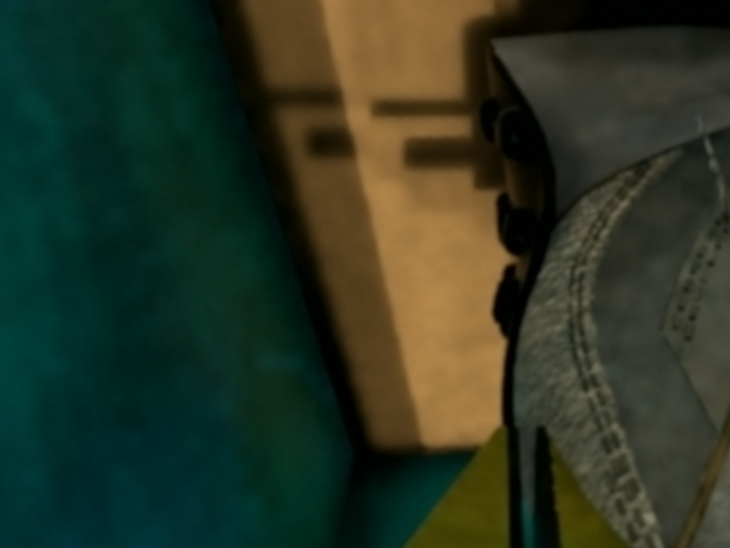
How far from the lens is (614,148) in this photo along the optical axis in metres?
0.13

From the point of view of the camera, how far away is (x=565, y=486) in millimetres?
79

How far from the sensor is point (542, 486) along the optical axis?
0.08 meters

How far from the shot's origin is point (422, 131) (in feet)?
0.57

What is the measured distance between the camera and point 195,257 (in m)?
0.15

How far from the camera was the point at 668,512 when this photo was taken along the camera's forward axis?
6.8 cm

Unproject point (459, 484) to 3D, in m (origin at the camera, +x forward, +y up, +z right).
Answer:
(0.081, -0.025, 0.012)

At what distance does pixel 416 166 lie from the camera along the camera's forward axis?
0.18 m

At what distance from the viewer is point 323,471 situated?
0.20 metres

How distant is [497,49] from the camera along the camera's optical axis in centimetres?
14.9

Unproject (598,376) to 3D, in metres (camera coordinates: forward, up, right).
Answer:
(0.084, -0.013, 0.029)
